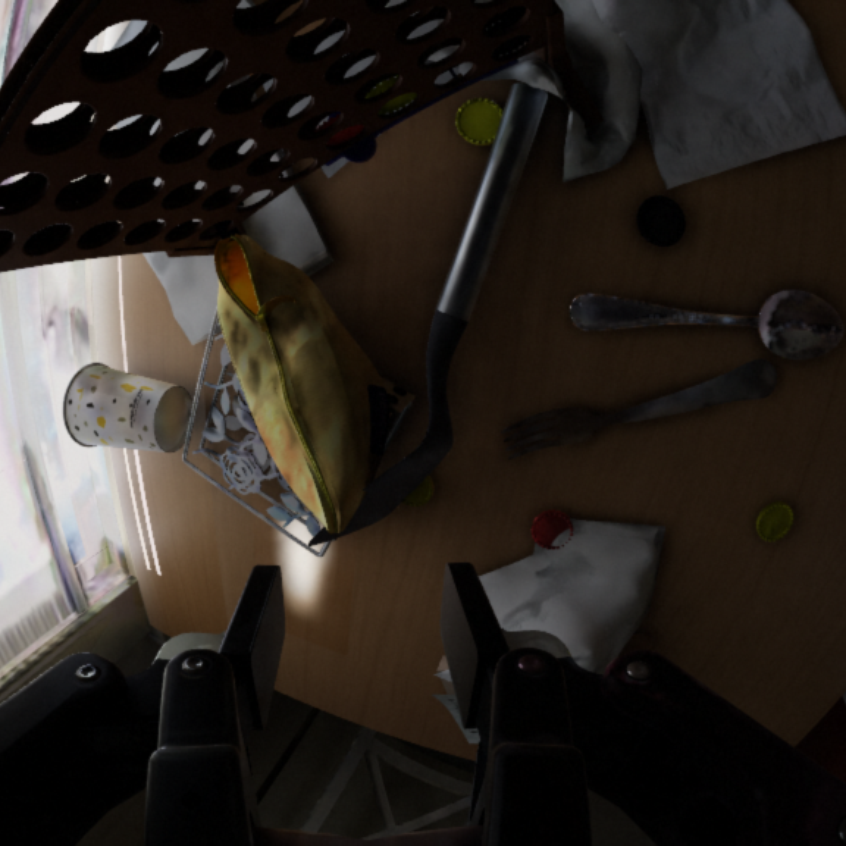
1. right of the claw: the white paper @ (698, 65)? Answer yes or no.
yes
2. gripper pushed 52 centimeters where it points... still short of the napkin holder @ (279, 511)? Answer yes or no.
no
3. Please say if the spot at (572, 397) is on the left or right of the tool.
right
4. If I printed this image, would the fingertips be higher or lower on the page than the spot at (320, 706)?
higher
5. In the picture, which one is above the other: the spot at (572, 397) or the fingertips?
the spot at (572, 397)
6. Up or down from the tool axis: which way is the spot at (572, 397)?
up
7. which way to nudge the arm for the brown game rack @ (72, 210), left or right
left
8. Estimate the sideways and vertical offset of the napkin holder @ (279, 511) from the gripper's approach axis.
66 millimeters left and 87 millimeters down
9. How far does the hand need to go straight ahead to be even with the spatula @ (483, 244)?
168 millimeters
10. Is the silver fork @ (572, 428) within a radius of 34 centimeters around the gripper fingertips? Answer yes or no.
yes
